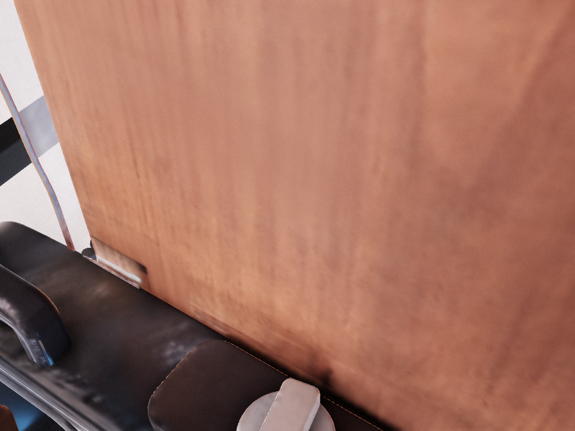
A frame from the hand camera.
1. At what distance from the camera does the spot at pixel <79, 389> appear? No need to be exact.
8 in
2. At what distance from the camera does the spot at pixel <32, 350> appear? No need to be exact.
8 in
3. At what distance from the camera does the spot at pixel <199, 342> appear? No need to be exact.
8 in
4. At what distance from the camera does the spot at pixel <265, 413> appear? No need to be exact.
7 in
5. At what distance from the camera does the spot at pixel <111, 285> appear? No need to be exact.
9 in
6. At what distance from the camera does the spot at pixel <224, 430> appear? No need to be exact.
7 in
